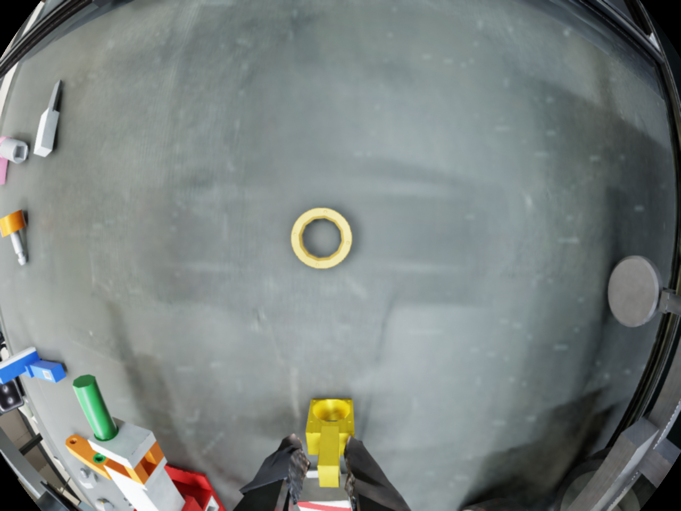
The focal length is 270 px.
**Question:** Estimate the gripper-frame move that brings the fingertips to the washer. Use a full sentence.
**Answer:** Using the gripper's own axes, the move from the fingertips to the washer is 0.4 inches to the left, 3.6 inches up and 1.0 inches forward.

**Question:** Report the horizontal and vertical correction that brings the gripper in line with the point at (75, 269). Use a full sentence.
**Answer:** Before approaching the point at (75, 269), the arm must first move 6.7 inches to the left and 2.7 inches up.

**Question:** tool tip to the point at (159, 444), distance please
Use a full sentence.
**Answer:** The distance separating the point at (159, 444) from the fingertips is 5.8 inches.

**Question:** Compute the lateral displacement of the point at (197, 209) from the center of the fingertips. Use a full sentence.
**Answer:** The arm's lateral step to align the jaws with the point at (197, 209) is 2.4 inches to the left.

**Question:** How far vertically does the point at (197, 209) sit from the gripper's forward line, in the gripper's own frame? Use a full sentence.
**Answer:** Seen from the wrist camera, the point at (197, 209) sits off the gripper axis vertically, at 3.9 inches up.

**Question:** The point at (197, 209): still ahead of the fingertips after they advance 2 inches in the direction they face?
**Answer:** No.

**Question:** How far forward along the approach axis does the point at (75, 269) sit relative to the gripper's fingertips? Use a full sentence.
**Answer:** The approach depth from the fingertips to the point at (75, 269) is about 1.3 inches.

